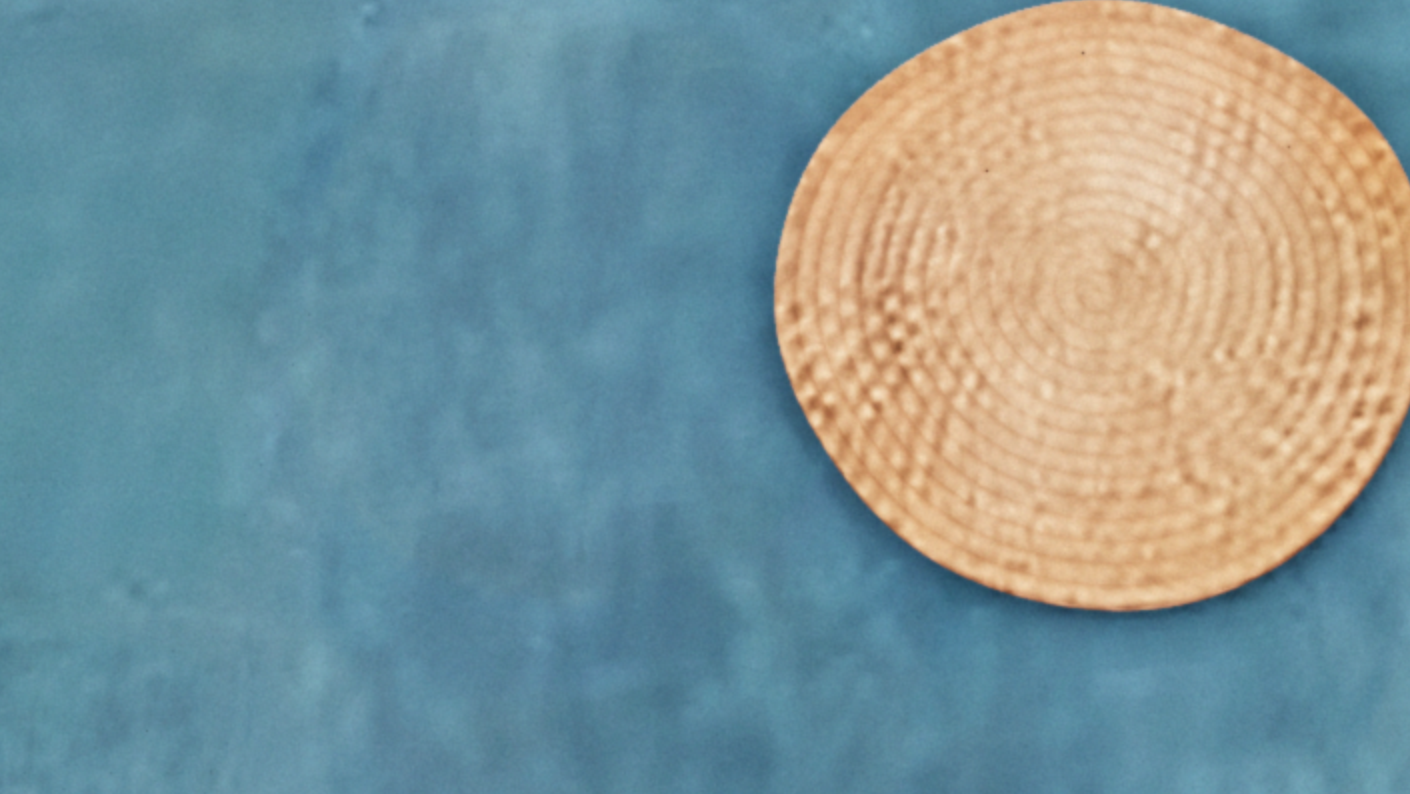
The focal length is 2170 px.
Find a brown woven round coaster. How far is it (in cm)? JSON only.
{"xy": [1205, 325], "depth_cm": 50.1}
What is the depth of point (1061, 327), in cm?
50.2
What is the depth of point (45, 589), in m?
0.498
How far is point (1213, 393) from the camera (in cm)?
49.4
